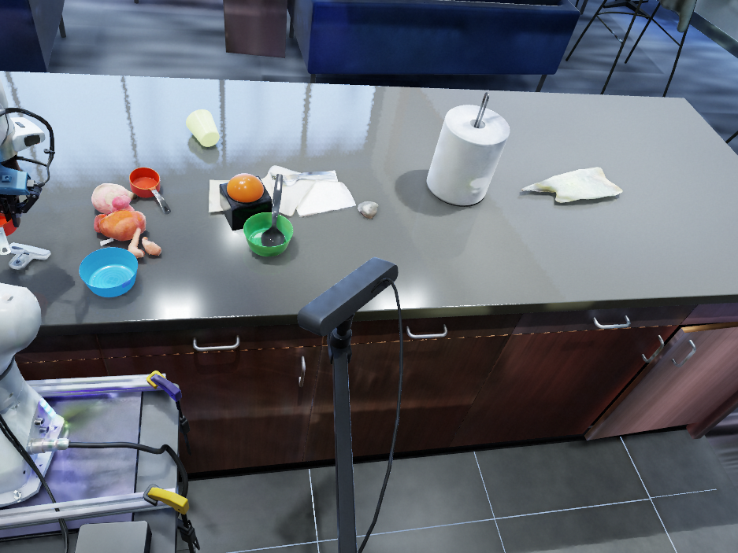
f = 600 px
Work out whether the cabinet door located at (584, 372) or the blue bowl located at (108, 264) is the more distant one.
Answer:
the cabinet door
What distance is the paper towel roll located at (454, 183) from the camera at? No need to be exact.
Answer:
1.6 metres
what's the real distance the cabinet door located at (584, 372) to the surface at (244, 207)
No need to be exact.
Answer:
1.1 metres
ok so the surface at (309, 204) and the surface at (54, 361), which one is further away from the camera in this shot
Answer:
the surface at (309, 204)
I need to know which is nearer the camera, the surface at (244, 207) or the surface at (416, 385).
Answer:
the surface at (244, 207)
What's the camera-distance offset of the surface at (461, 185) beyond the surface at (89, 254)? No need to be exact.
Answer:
0.3 metres
